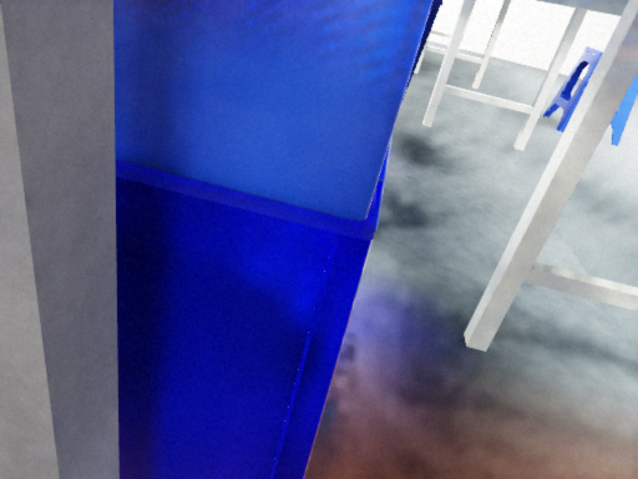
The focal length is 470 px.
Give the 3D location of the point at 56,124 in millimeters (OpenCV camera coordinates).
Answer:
(-69, -30, 123)

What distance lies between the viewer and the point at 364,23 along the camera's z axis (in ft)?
0.681

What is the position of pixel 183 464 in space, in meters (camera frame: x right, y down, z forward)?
(-0.102, 0.170, 0.354)

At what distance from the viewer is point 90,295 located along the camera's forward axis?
0.547 ft

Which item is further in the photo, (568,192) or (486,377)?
(486,377)

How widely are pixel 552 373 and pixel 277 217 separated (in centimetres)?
84.8

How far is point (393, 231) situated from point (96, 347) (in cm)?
111.2

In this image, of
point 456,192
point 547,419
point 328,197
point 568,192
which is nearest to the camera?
point 328,197

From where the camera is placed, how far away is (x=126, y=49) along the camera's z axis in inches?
9.01

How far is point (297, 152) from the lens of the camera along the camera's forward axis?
24.2 cm

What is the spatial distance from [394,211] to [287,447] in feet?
3.562

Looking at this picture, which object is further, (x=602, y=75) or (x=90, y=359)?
(x=602, y=75)

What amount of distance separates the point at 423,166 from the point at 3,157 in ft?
5.631

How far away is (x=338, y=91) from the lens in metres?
0.224

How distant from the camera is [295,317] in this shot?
274 mm

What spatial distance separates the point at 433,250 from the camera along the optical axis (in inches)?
47.80

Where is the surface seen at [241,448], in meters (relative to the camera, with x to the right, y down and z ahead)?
(-0.056, 0.150, 0.336)

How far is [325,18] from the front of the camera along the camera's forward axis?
20.9 cm

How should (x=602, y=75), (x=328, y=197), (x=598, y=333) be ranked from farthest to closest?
1. (x=598, y=333)
2. (x=602, y=75)
3. (x=328, y=197)

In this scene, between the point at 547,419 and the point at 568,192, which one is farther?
the point at 547,419

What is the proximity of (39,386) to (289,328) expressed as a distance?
0.145m

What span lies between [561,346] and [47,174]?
1058 millimetres

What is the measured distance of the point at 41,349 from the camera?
14.5 centimetres
